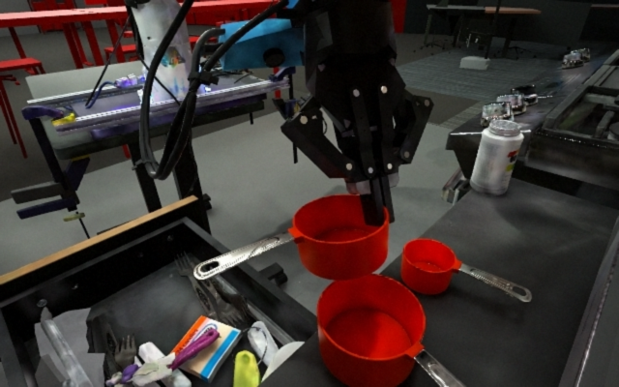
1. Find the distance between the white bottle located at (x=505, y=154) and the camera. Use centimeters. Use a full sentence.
The distance between the lens and the white bottle located at (x=505, y=154) is 48.4 centimeters.
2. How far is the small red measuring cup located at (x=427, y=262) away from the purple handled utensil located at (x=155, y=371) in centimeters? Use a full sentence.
Measured point to point, the small red measuring cup located at (x=427, y=262) and the purple handled utensil located at (x=155, y=371) are 32.9 centimeters apart.
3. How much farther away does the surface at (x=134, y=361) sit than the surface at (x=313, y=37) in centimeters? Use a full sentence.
Relative to the surface at (x=313, y=37), the surface at (x=134, y=361) is further back by 19.1 centimeters.
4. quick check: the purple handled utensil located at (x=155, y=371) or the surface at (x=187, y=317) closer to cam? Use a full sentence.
Comparing the purple handled utensil located at (x=155, y=371) with the surface at (x=187, y=317), the nearer to the camera is the purple handled utensil located at (x=155, y=371).
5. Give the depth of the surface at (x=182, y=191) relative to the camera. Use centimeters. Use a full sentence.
The surface at (x=182, y=191) sits 108.3 centimeters from the camera.
